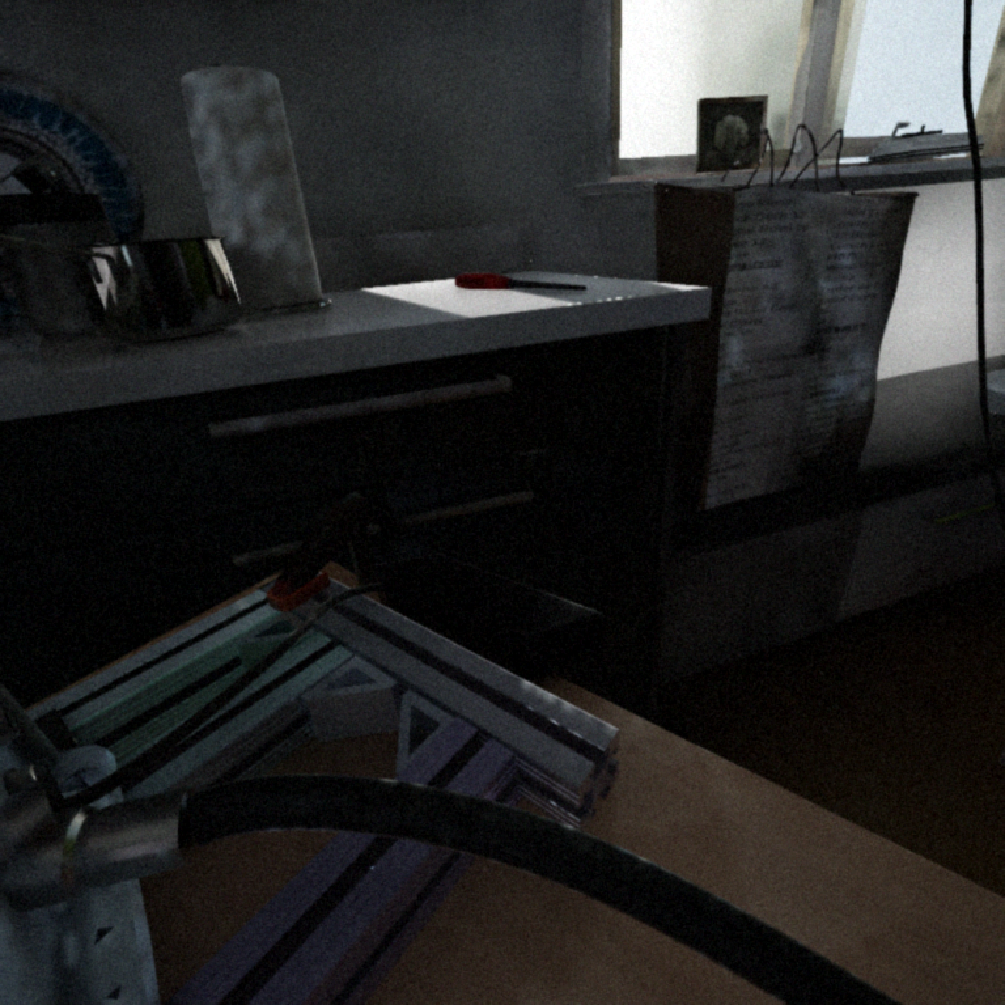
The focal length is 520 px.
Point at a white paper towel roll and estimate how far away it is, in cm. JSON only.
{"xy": [245, 182], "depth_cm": 68.7}
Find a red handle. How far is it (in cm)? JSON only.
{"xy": [462, 280], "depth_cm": 89.8}
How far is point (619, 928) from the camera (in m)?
0.209
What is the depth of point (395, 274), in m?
1.118
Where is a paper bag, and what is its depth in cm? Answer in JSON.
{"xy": [802, 363], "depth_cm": 95.9}
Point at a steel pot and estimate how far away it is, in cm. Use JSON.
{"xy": [145, 308], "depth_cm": 56.7}
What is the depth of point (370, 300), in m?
0.868
